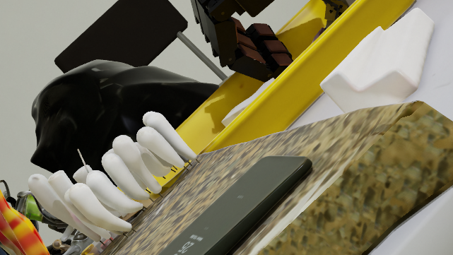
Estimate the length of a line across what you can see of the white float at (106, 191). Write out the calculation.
Real size ≈ 5.2 cm
Opposite edges: (87, 177), (134, 211)
Size in the image = √((134 − 87)² + (211 − 177)²) = 58 px
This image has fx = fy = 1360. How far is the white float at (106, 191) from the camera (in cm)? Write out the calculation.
Depth = focal length × real size / size in the image = 1360 × 5.2 / 58 = 121.9 cm
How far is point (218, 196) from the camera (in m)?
1.040
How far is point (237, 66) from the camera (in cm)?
150.6
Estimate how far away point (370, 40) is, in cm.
119.4
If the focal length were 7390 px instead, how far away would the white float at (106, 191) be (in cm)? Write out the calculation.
Depth = focal length × real size / size in the image = 7390 × 5.2 / 58 = 662.6 cm
